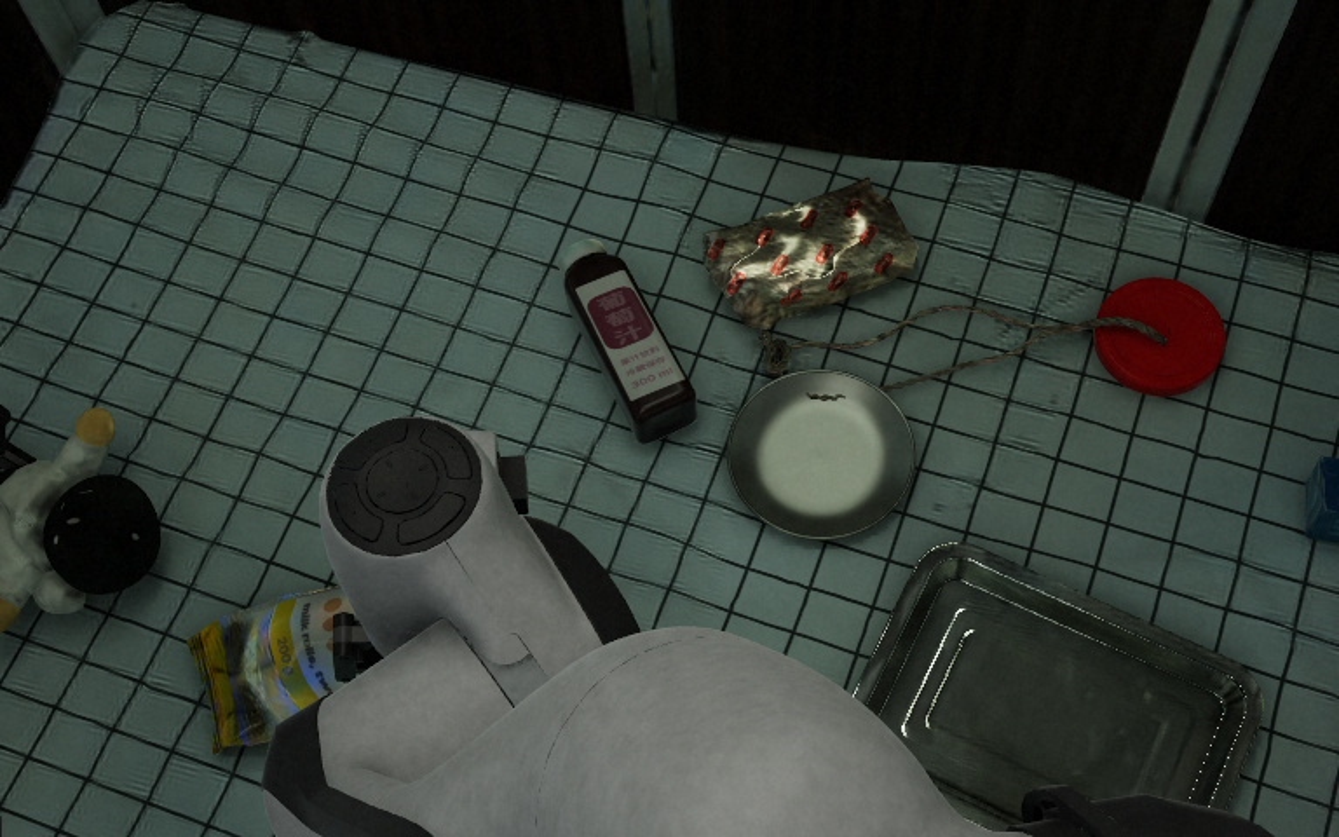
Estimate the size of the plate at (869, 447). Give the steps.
Real size ≈ 13.4 cm
Edges: (727, 455), (915, 455)
Size in pixels = 915 − 727 = 188 px
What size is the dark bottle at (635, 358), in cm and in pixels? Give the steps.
Real size ≈ 14.6 cm
Edges: (583, 258), (674, 432)
Size in pixels = √((674 − 583)² + (432 − 258)²) = 196 px
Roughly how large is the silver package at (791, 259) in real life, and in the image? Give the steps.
Real size ≈ 14.5 cm
Edges: (718, 287), (899, 218)
Size in pixels = √((899 − 718)² + (287 − 218)²) = 194 px
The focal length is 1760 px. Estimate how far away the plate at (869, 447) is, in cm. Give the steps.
Depth = focal length × real size / size in pixels = 1760 × 13.4 / 188 = 125.4 cm
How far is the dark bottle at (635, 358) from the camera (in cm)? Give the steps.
Depth = focal length × real size / size in pixels = 1760 × 14.6 / 196 = 131.1 cm
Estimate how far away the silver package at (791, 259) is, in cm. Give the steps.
Depth = focal length × real size / size in pixels = 1760 × 14.5 / 194 = 131.5 cm
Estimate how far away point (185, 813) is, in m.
1.183
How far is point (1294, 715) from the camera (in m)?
1.172
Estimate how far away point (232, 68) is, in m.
1.450
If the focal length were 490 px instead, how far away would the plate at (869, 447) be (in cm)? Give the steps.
Depth = focal length × real size / size in pixels = 490 × 13.4 / 188 = 34.9 cm
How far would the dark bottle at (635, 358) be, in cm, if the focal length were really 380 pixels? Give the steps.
Depth = focal length × real size / size in pixels = 380 × 14.6 / 196 = 28.3 cm
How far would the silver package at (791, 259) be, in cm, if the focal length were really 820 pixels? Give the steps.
Depth = focal length × real size / size in pixels = 820 × 14.5 / 194 = 61.3 cm
